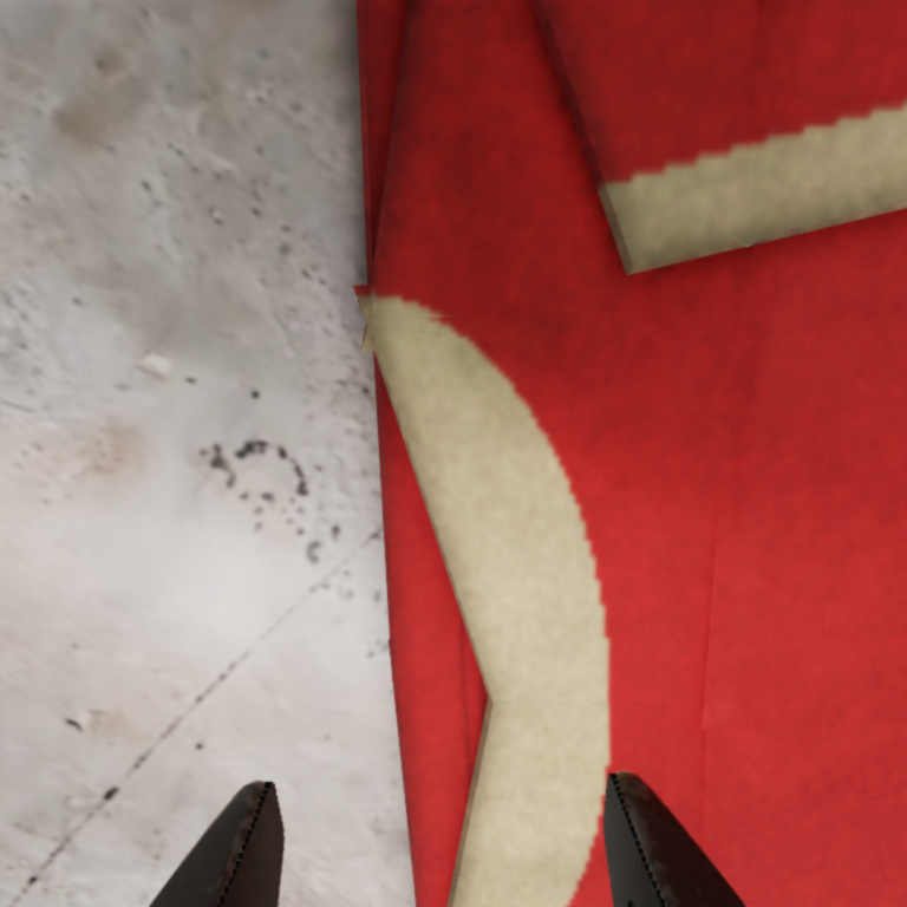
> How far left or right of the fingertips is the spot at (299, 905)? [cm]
3.6 cm left
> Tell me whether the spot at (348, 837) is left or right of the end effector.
left
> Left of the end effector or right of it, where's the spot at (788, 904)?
right
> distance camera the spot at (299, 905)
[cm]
18.5 cm
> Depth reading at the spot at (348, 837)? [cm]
17.9 cm
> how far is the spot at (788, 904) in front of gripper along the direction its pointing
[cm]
3.3 cm
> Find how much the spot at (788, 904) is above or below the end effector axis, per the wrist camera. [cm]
7.6 cm down
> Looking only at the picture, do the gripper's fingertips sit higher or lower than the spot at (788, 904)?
higher
